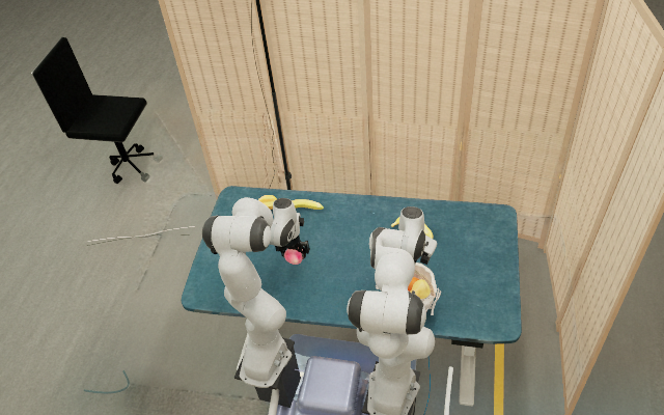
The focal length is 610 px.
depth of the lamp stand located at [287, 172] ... 3.22 meters
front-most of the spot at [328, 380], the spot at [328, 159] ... the spot at [328, 380]
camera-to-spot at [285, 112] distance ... 3.32 meters
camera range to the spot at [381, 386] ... 2.13 meters
